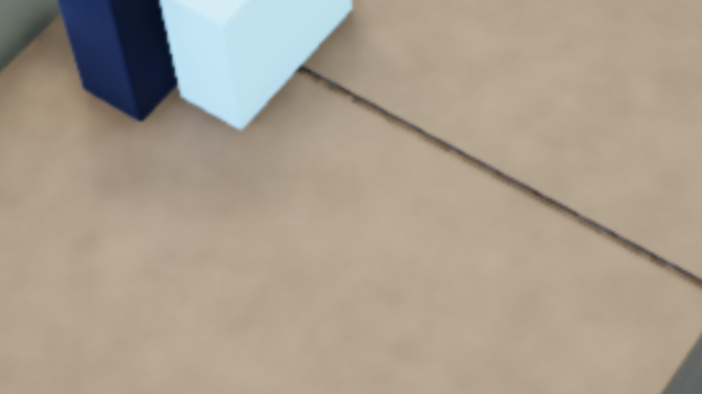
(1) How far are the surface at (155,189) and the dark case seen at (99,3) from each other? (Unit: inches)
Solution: 4 inches.
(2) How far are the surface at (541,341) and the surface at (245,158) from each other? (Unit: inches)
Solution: 7 inches.
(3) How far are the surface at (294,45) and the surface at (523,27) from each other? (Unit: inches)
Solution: 5 inches.
